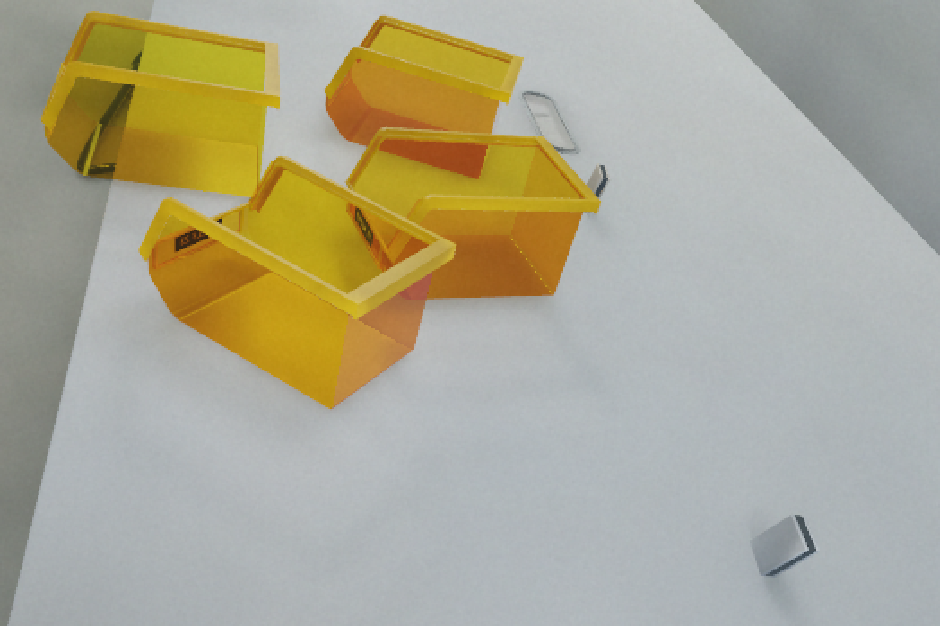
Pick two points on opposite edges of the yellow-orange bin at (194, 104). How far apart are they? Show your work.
Actual size: about 18.8 cm
Edge pixels: (147, 184), (176, 25)
Size in pixels = sqrt((176 - 147)^2 + (184 - 25)^2) = 162 px
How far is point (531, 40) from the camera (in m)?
1.728
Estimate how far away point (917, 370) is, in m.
1.159
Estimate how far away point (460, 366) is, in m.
0.914
